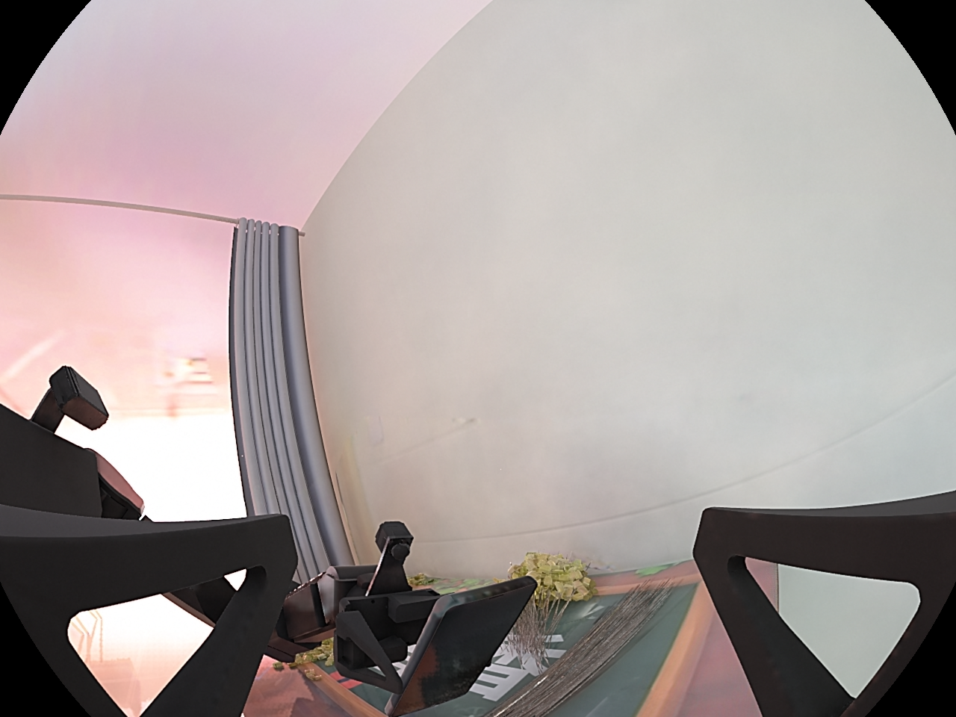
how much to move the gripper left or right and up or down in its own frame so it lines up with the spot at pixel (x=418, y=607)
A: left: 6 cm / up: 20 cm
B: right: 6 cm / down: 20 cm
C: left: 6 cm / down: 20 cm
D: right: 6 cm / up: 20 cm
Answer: C
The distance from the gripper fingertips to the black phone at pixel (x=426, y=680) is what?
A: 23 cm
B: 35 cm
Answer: A
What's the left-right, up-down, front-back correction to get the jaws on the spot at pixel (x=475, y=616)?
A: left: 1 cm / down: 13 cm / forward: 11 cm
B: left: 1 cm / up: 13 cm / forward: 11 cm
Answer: A
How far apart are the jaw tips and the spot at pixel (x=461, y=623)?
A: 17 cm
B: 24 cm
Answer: A
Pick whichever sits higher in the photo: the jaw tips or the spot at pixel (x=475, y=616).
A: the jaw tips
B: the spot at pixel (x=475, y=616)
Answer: A
